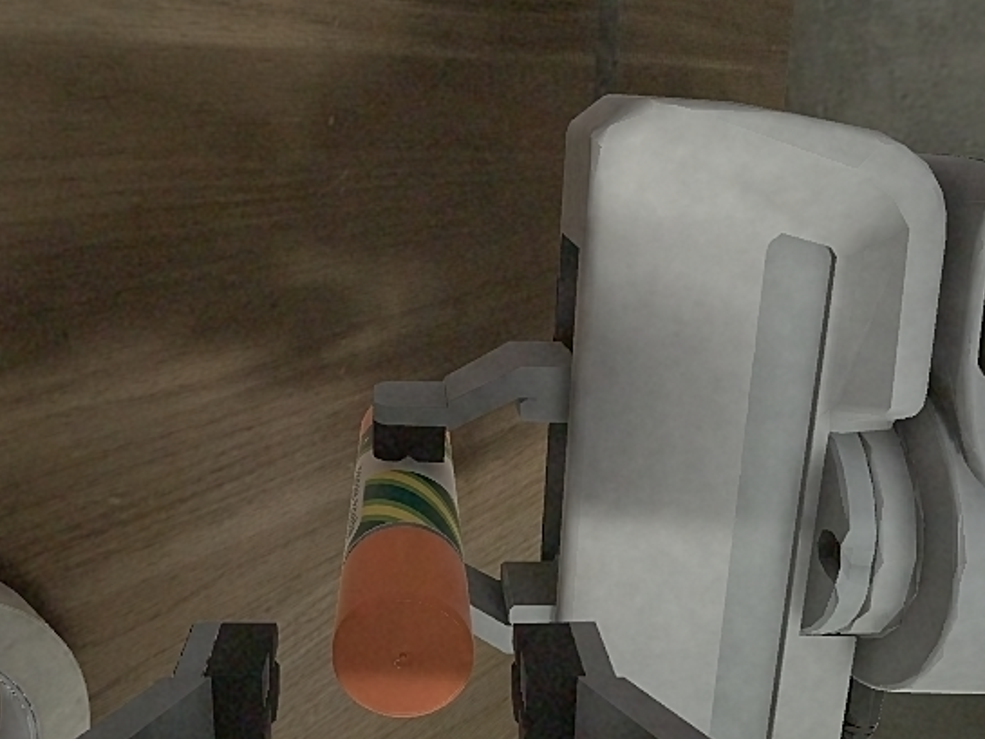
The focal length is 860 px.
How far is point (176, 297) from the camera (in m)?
0.28
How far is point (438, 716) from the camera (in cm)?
42.4
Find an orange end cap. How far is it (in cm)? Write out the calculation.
Pixel: (403, 600)
Edges: (334, 621), (471, 621)
Size in the image = 471 - 334 = 137 px
Physical size ~ 2.5 cm
Distance = focal length * physical size / size in the image = 860 * 2.5 / 137 = 15.7 cm
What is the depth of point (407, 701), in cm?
15.9
